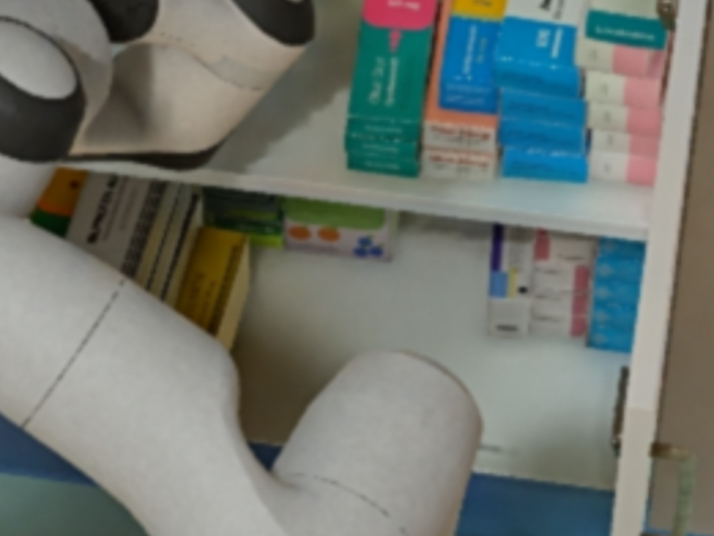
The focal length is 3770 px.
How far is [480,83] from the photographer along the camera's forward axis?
9.186 feet

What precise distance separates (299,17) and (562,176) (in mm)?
331

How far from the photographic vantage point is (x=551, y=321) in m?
3.221

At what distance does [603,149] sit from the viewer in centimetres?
283.8

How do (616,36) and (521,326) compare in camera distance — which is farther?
(521,326)

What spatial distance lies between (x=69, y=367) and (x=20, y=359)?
2.9cm

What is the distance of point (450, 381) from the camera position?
229.3 cm

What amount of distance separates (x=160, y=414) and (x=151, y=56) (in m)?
0.494

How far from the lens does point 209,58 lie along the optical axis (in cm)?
261.2

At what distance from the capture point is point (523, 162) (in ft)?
9.376

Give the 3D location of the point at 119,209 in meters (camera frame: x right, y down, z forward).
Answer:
(-0.194, -0.048, 3.072)

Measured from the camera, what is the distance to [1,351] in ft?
7.237

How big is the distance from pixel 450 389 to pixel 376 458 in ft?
0.246

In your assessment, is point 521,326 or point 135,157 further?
point 521,326

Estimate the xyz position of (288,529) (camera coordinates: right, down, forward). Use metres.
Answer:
(-0.040, 0.153, 2.204)

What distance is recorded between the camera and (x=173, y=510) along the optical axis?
7.273ft
